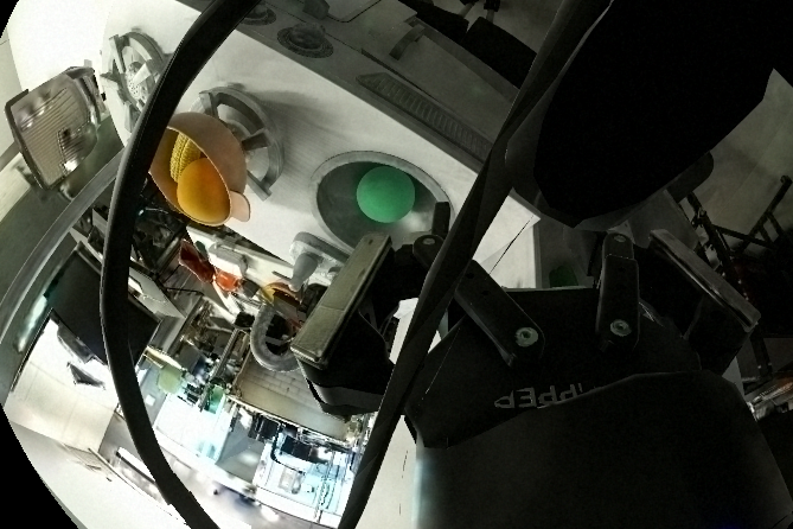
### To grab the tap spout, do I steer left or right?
Left

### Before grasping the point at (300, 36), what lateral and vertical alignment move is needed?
Left by 16.8 centimeters; up by 11.1 centimeters

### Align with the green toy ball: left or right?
Left

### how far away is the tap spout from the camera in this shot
31.1 centimeters

